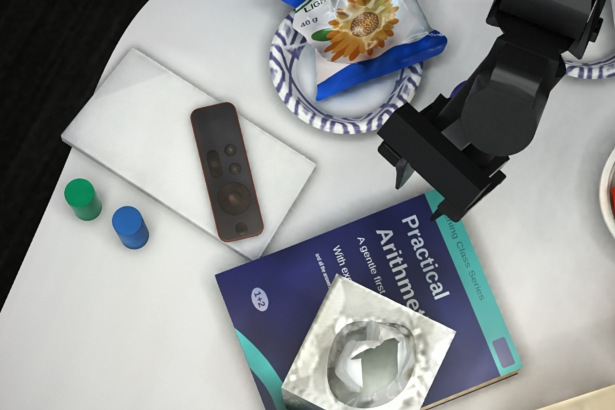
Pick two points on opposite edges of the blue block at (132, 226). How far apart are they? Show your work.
Real size: about 2.8 cm
Edge pixels: (117, 234), (144, 221)
Apparent size = sqrt((144 - 117)^2 + (234 - 221)^2) = 30 px
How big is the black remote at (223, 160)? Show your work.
Real size: about 13.9 cm
Edge pixels: (211, 105), (242, 238)
Apparent size = sqrt((242 - 211)^2 + (238 - 105)^2) = 137 px
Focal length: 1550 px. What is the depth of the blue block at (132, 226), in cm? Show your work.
Depth = focal length * real size / apparent size = 1550 * 2.8 / 30 = 144.7 cm
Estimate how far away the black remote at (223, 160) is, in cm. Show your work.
Depth = focal length * real size / apparent size = 1550 * 13.9 / 137 = 157.3 cm
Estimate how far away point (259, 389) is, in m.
1.442
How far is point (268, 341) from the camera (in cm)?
145.3
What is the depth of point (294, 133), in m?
1.549
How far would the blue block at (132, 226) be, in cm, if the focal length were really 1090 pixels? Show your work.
Depth = focal length * real size / apparent size = 1090 * 2.8 / 30 = 101.7 cm
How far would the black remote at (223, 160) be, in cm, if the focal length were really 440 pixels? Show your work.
Depth = focal length * real size / apparent size = 440 * 13.9 / 137 = 44.6 cm
